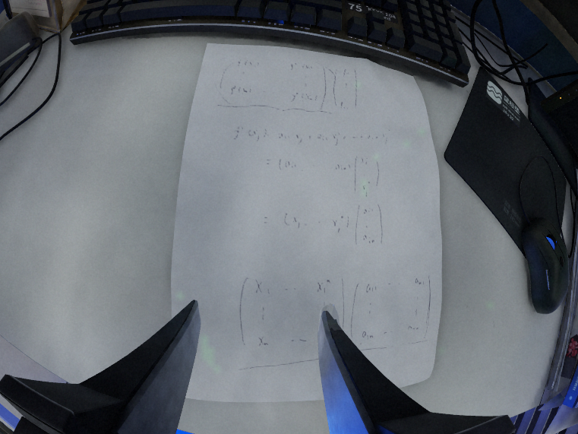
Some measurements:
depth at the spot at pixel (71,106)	6.9 in
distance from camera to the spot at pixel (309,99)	8.1 in
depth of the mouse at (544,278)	7.5 in
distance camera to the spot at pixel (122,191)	6.8 in
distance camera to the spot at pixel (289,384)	6.6 in
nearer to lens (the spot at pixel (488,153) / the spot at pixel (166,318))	The spot at pixel (166,318)
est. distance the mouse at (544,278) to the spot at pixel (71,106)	20.4 in
